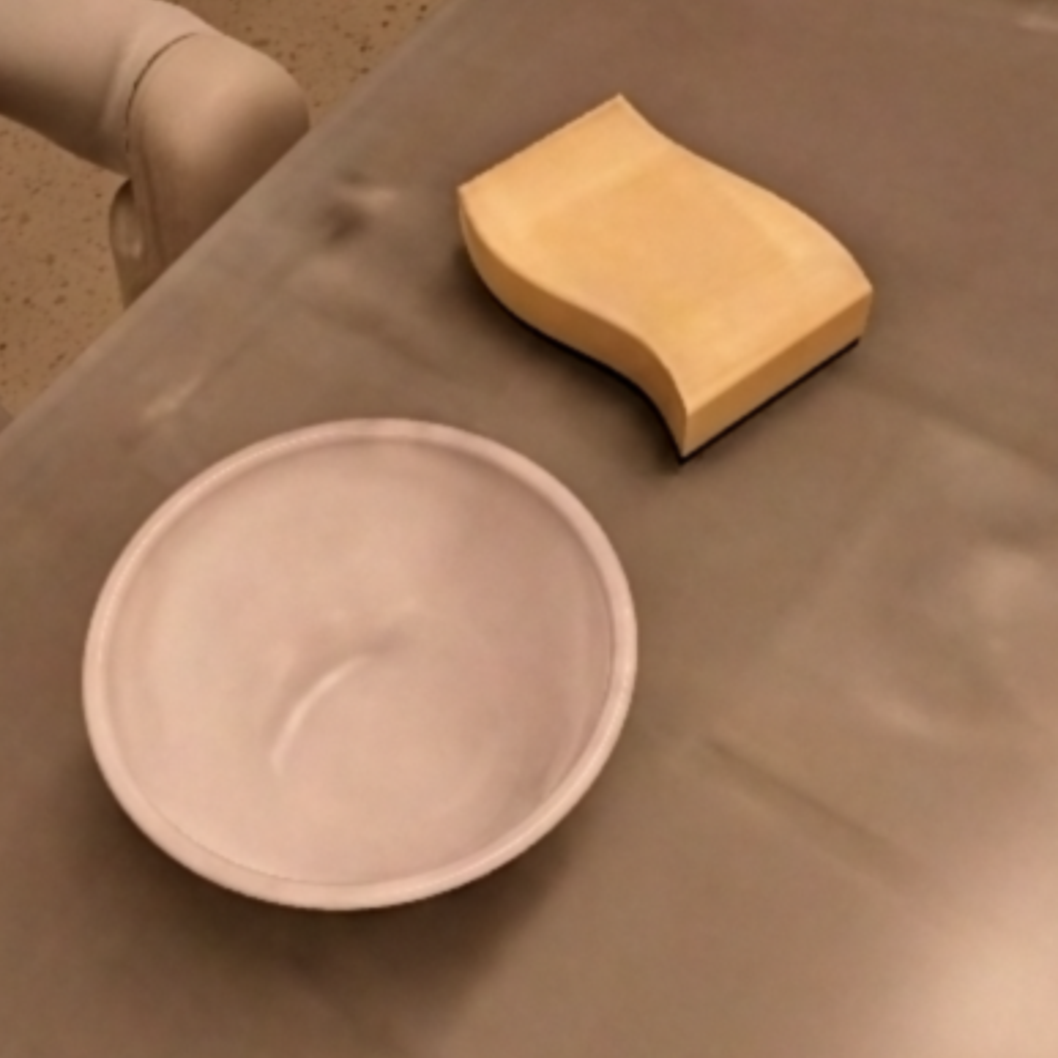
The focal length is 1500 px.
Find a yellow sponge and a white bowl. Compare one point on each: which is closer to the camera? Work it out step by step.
Yellow sponge: at (594, 198), depth: about 46.4 cm
White bowl: at (438, 728), depth: about 40.1 cm
Compare the depths: 40.1 < 46.4
Answer: white bowl
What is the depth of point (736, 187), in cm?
46.0
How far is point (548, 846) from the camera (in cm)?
38.8
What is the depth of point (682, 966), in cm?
36.8
